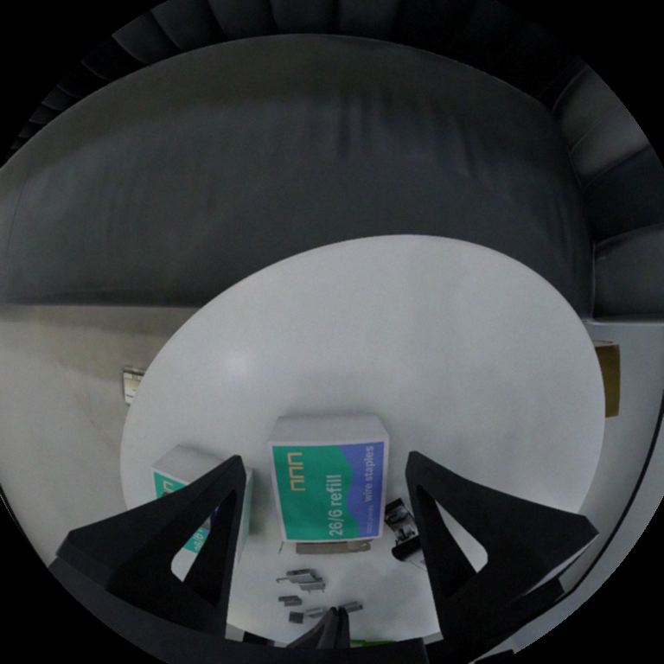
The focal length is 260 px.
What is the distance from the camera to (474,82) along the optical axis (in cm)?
21.8

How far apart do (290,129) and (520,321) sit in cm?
28.6

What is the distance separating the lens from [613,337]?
0.731 metres

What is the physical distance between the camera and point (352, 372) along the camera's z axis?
0.136 m

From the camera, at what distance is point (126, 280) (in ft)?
0.763

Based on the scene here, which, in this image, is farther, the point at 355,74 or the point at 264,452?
the point at 355,74

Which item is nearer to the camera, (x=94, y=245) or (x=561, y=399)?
(x=561, y=399)

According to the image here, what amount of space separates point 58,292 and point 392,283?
478 mm

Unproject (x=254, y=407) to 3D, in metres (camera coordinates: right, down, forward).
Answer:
(-0.043, 0.042, 0.134)

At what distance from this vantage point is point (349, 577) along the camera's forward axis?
140 millimetres

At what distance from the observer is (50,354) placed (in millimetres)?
610

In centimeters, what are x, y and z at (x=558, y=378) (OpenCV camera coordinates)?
(17.8, 3.6, 14.2)

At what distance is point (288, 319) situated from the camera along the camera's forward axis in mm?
134

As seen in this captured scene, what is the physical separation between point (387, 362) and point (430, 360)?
0.026m

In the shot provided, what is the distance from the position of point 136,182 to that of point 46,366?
1.156 metres

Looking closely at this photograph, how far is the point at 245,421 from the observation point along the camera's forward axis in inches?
5.29

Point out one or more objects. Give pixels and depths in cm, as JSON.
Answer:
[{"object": "open staple box", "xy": [338, 501], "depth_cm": 10.3}]

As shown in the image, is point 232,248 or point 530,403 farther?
point 232,248
